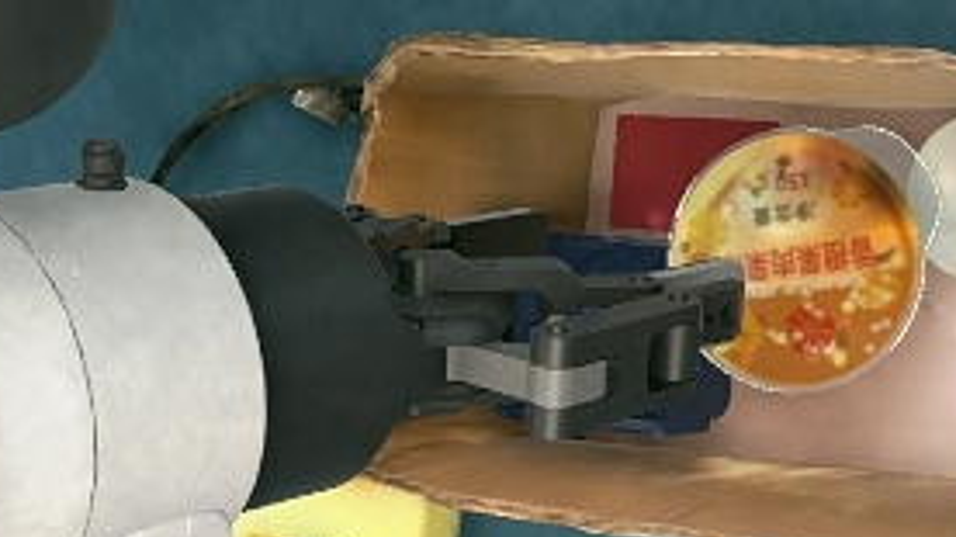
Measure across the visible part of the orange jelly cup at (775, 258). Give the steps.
Real span ~ 8.4 cm
Edge pixels: (665, 258), (928, 258)
Apparent span = 928 - 665 = 263 px
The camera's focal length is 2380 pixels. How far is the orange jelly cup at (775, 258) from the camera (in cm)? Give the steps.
Distance = focal length * real span / apparent span = 2380 * 8.4 / 263 = 76.0 cm
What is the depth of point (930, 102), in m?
0.733
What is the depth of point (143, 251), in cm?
50.1
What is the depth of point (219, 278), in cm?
50.9
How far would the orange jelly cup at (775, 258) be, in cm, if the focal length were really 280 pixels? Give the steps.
Distance = focal length * real span / apparent span = 280 * 8.4 / 263 = 8.9 cm
